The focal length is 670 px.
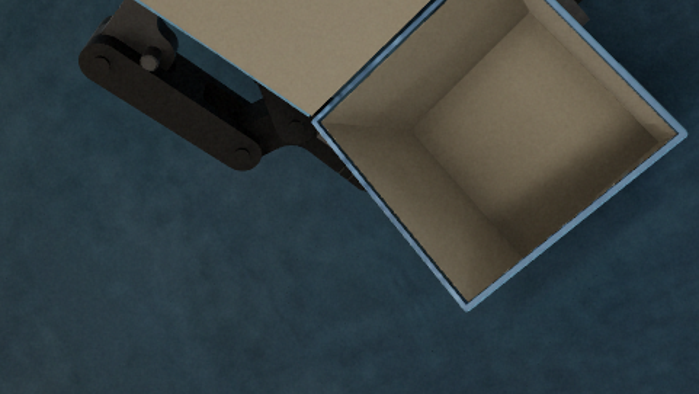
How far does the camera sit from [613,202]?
0.859ft

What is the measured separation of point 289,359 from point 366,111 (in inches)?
6.18

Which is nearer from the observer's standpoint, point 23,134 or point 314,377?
point 314,377

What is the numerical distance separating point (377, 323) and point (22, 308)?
0.215 m

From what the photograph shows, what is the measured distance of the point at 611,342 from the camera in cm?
26.7

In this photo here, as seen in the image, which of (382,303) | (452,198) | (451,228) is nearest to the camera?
(451,228)

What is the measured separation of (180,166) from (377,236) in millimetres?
110

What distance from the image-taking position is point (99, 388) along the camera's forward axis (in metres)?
0.373

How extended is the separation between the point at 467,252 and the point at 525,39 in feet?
0.293

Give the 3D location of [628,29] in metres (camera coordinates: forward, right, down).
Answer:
(0.255, 0.108, -0.065)

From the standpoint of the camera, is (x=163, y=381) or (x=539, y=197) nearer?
(x=539, y=197)

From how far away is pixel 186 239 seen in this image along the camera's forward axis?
34.4 centimetres

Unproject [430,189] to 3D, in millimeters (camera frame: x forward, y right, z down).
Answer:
(228, 28, -3)

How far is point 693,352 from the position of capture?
0.255 m

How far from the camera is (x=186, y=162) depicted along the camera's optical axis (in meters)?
0.341

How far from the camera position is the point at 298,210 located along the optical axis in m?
0.317

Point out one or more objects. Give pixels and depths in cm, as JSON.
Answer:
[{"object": "blue box", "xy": [475, 131], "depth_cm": 25.8}]

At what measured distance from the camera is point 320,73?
0.592ft
